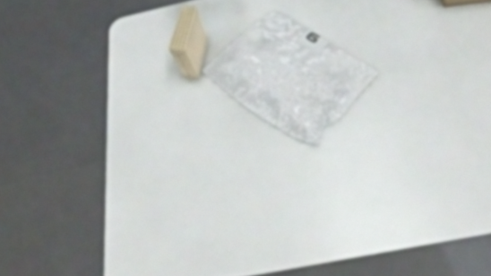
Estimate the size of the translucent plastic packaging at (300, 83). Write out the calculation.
Actual size ≈ 26.9 cm
Opposite edges: (234, 41), (345, 111)
Size in pixels = √((345 - 234)² + (111 - 41)²) = 131 px
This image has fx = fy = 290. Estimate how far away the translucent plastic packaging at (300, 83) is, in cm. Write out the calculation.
Distance = focal length · actual size / size in pixels = 290 · 26.9 / 131 = 59.5 cm
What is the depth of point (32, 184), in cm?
145.4
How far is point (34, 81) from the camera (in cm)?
173.9
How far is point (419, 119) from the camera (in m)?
0.496
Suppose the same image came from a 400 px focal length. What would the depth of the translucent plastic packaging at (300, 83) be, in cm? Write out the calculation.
Distance = focal length · actual size / size in pixels = 400 · 26.9 / 131 = 82.1 cm
